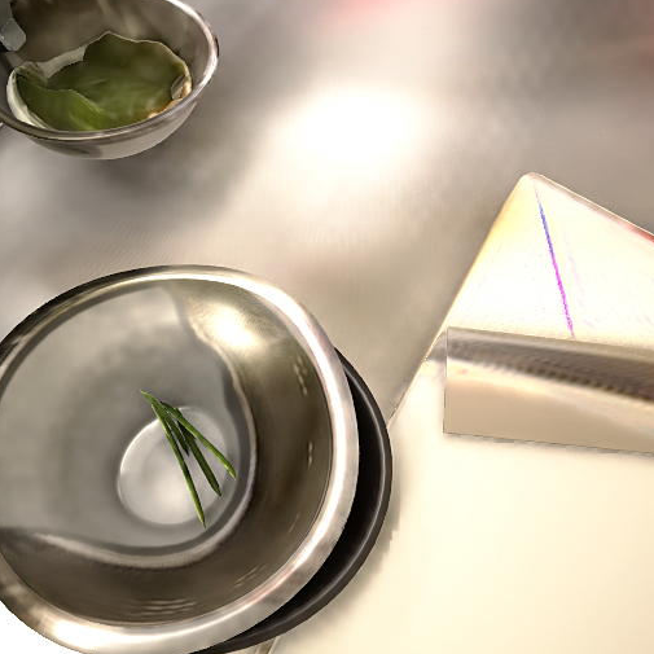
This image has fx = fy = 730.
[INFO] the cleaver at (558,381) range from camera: 20 inches
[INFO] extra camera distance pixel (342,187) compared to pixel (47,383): 8 inches
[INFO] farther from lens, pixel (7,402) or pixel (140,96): pixel (140,96)
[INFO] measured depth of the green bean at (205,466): 18 inches
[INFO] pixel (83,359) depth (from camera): 17 inches
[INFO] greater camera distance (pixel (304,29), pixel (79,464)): pixel (304,29)
